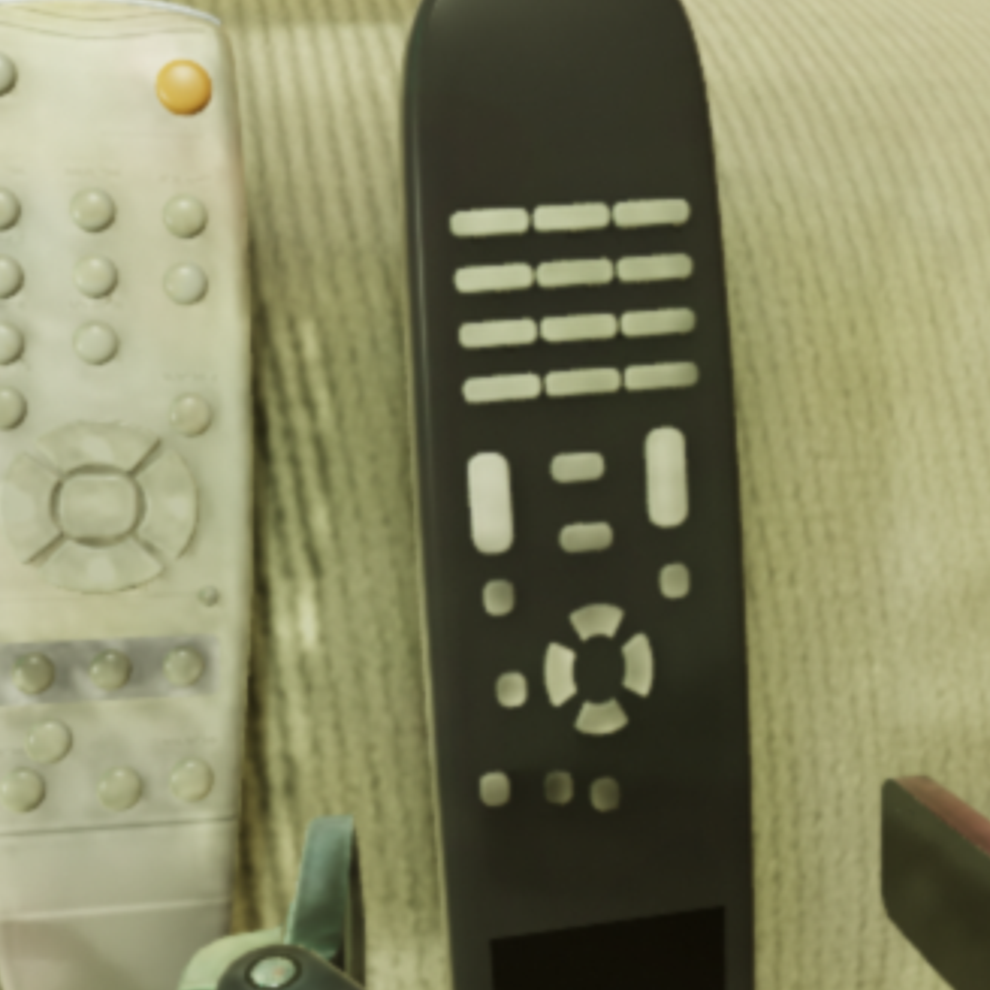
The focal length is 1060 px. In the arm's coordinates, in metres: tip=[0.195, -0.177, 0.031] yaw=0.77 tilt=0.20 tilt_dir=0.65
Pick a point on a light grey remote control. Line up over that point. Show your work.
Light grey remote control: pixel (137, 499)
Where the gripper would land: (572, 792)
Error right in the image ~ -0.067 m
Error up in the image ~ 0.055 m
Image right, in the arm's axes = (cos(yaw), sin(yaw)) = (cos(0.77), sin(0.77)) = (0.718, 0.696)
Image up, in the arm's axes = (-sin(yaw), cos(yaw)) = (-0.696, 0.718)
Move = error right * image right + error up * image up = -0.067 * (0.718, 0.696) + 0.055 * (-0.696, 0.718) = (-0.086, -0.007) m
New position = tip + move = (0.195, -0.177) + (-0.086, -0.007) = (0.109, -0.184) m
Distance to move = sqrt((-0.086)**2 + (-0.007)**2) = 0.086 m
Lined up already (within 0.02 m)? 0.086 >= 0.02, so no
